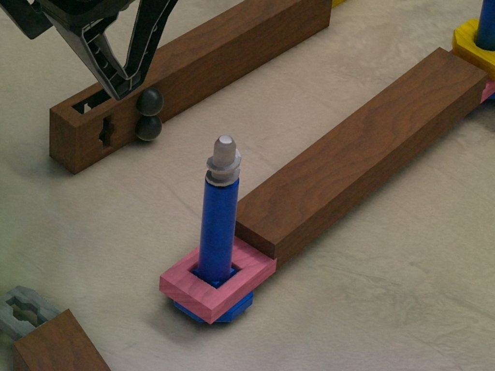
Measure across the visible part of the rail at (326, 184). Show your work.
Physical size ≈ 3.0 cm
Edges: (300, 153), (348, 211)
Size in the image = √((348 - 300)² + (211 - 153)²) = 75 px
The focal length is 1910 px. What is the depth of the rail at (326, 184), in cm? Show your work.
Distance from the camera = focal length × physical size / size in the image = 1910 × 3.0 / 75 = 76.4 cm
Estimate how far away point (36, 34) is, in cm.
76.2
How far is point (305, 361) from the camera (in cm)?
71.7
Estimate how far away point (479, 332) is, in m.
0.735
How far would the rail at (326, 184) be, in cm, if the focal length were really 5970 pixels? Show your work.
Distance from the camera = focal length × physical size / size in the image = 5970 × 3.0 / 75 = 238.8 cm
